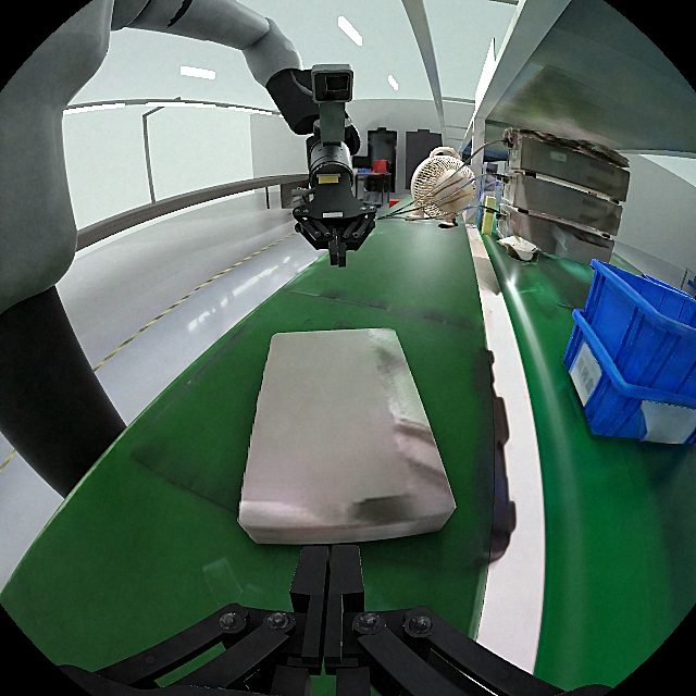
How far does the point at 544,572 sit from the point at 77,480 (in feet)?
1.272

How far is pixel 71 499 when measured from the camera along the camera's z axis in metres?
0.141

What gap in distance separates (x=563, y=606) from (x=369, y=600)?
12.1 cm

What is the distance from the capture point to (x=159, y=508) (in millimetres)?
156

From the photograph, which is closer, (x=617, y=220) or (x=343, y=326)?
(x=343, y=326)

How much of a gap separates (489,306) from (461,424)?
0.238 m

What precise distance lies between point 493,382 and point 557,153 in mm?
690

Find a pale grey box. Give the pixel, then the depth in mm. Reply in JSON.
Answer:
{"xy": [319, 440], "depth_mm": 179}

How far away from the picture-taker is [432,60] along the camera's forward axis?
102.7cm

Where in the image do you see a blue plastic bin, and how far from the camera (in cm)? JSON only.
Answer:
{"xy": [618, 408], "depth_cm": 17.2}

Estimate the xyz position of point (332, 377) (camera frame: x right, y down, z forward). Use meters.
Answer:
(-0.012, 0.023, 0.228)

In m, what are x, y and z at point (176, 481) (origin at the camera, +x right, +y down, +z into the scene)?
(-0.124, 0.097, 0.176)

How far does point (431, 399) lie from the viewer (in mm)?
248

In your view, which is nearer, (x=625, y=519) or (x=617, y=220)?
(x=625, y=519)

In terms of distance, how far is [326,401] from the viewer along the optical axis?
207 millimetres

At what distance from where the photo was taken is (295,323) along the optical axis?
353 millimetres

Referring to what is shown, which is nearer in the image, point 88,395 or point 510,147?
point 88,395

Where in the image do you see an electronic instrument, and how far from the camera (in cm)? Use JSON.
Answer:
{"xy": [544, 153], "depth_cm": 51.8}

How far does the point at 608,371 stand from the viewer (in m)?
0.179

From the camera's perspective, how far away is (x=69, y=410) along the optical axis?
17.4 centimetres
